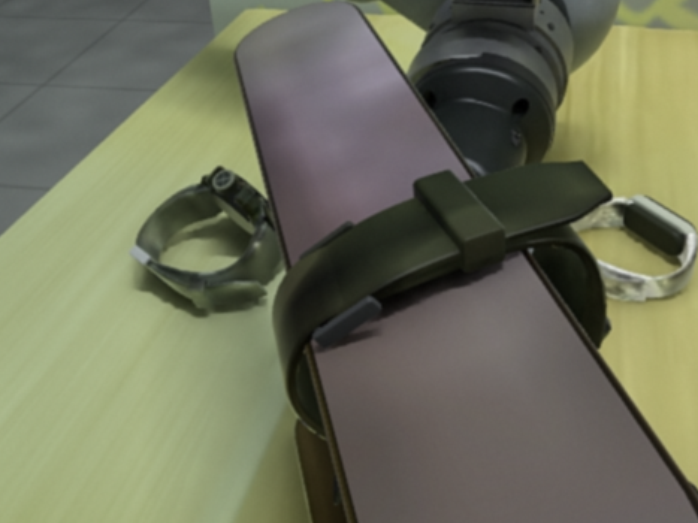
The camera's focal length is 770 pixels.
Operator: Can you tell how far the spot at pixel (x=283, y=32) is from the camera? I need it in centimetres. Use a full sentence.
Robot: In this image, the depth of the spot at pixel (x=283, y=32) is roughly 26.8 cm.
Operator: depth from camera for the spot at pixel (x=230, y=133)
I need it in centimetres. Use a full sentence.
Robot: The distance from the camera to the spot at pixel (x=230, y=133) is 52.8 cm.
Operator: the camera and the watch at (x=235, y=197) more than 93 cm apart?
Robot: No.
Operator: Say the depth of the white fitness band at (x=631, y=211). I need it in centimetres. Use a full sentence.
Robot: The distance between the lens and the white fitness band at (x=631, y=211) is 40.4 cm.
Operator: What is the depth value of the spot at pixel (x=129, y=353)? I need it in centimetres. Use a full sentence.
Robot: From the lens, the spot at pixel (x=129, y=353) is about 35.5 cm away.
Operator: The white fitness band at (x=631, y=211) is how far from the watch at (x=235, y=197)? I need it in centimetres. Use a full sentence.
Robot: Taking depth into account, the watch at (x=235, y=197) and the white fitness band at (x=631, y=211) are 20.7 cm apart.
